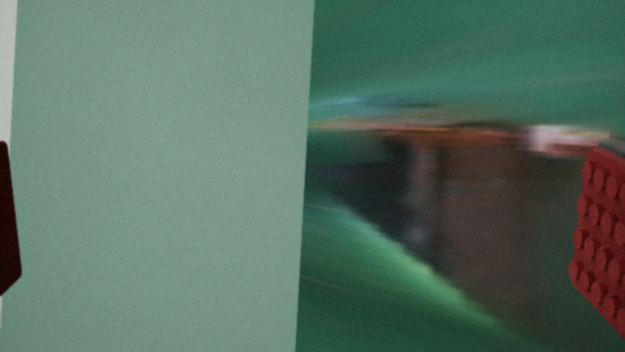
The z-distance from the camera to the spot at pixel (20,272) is 9.7 centimetres.
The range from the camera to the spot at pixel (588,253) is 9.1 centimetres.
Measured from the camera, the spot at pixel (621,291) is 8.3 centimetres away.
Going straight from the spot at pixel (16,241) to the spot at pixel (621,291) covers 8.6 centimetres.
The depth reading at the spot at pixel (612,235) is 8.5 centimetres.
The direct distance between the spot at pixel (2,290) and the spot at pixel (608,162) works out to 8.7 centimetres.
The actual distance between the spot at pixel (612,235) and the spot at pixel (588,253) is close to 0.7 centimetres.
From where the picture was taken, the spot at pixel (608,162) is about 8.7 centimetres away.
